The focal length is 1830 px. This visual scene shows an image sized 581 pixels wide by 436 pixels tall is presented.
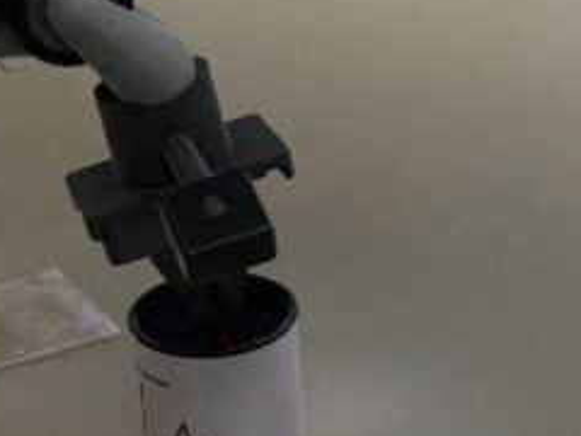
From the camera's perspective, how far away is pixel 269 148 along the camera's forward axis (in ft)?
2.862

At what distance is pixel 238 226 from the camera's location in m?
0.789

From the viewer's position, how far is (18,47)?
2.718ft

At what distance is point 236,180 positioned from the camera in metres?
0.806

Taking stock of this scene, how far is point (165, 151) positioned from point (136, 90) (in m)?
0.032

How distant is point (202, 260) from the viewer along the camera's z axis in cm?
78.5

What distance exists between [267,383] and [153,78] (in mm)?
164

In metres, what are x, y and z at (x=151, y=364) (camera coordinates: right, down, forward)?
(-0.068, 0.071, 0.891)

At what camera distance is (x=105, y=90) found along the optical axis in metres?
0.864

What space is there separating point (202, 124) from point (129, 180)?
4.5 cm

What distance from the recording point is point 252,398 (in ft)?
2.921

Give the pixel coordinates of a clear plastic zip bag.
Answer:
(54,301)

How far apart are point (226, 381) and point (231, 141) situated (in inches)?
4.56

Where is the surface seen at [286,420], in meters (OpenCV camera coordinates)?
(-0.002, 0.100, 0.912)

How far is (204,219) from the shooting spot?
0.793m
